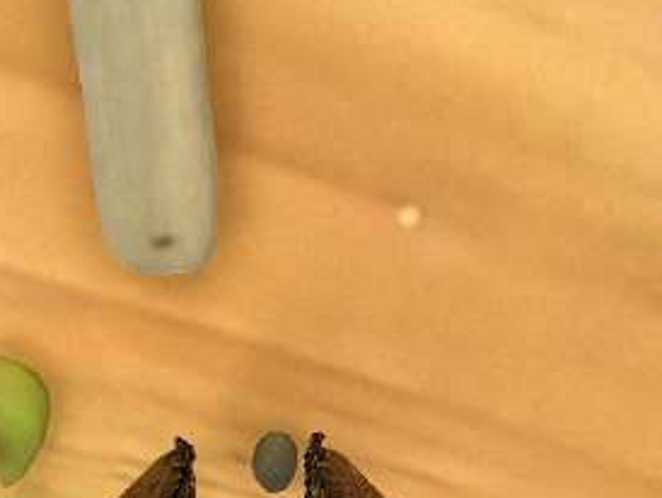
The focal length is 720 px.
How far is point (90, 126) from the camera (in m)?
0.11
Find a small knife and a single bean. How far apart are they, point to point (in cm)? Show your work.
Small knife: at (165, 83), depth ≈ 10.8 cm
Single bean: at (274, 455), depth ≈ 13.5 cm
Gap in the image plane ≈ 6.7 cm
Depth gap = 13.5 - 10.8 = 2.7 cm
Total distance = sqrt(gap in the image plane^2 + depth gap^2) = sqrt(6.7^2 + 2.7^2) = 7.2 cm
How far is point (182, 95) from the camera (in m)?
0.11
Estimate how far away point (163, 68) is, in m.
0.11
